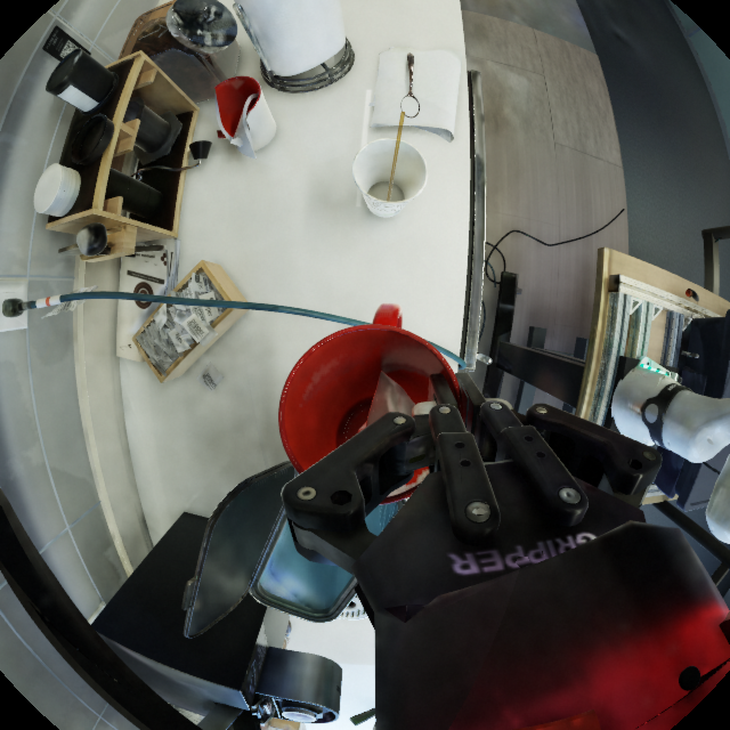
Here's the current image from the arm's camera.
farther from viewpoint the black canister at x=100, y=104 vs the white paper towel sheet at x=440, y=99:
white paper towel sheet
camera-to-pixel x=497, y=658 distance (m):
0.028
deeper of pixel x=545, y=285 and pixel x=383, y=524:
pixel x=545, y=285
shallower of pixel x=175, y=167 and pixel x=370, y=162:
pixel x=370, y=162
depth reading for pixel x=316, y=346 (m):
0.167
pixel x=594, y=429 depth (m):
0.099
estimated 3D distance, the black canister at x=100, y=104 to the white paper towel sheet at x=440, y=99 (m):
0.507
